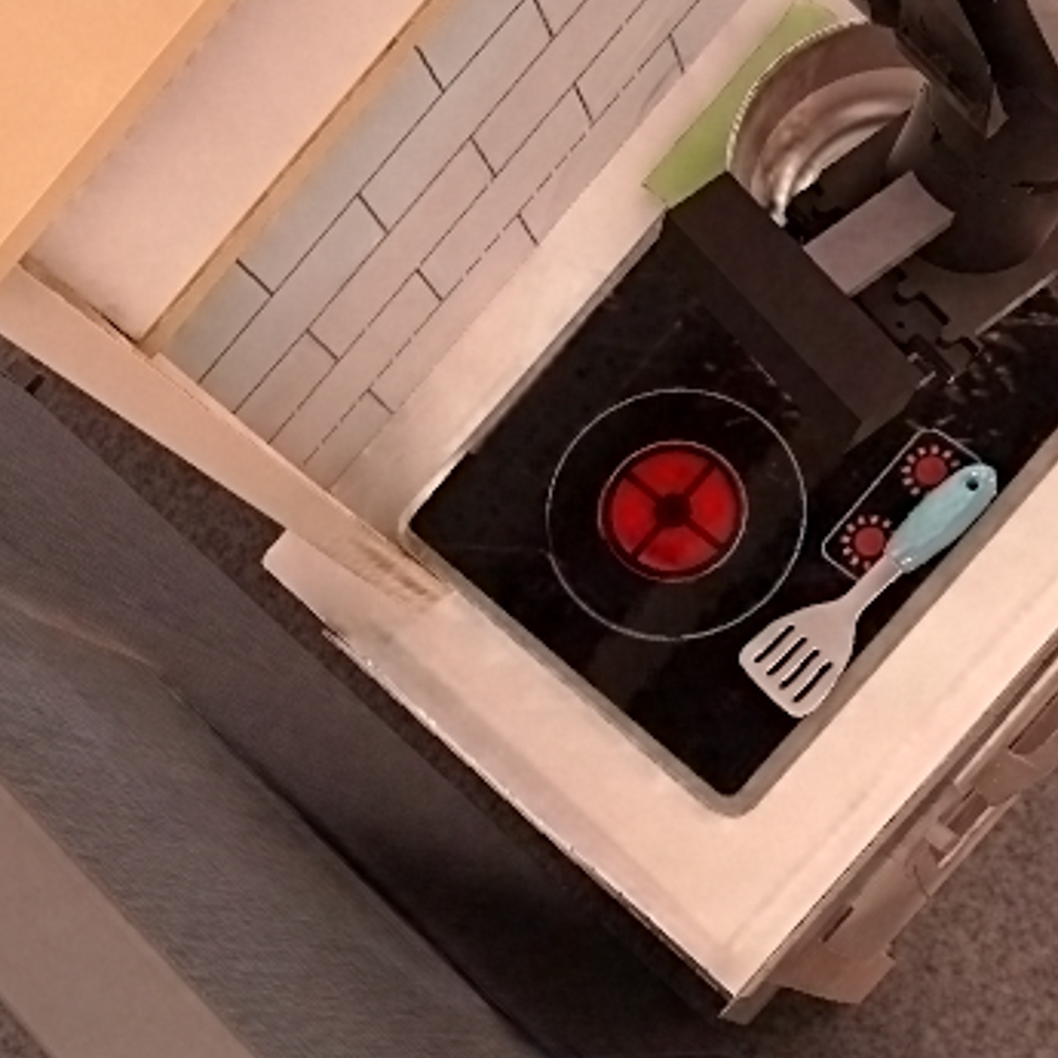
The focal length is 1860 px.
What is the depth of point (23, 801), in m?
0.550
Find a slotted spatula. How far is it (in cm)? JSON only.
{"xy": [958, 507], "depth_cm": 72.3}
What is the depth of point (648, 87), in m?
0.807
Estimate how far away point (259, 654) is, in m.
1.263
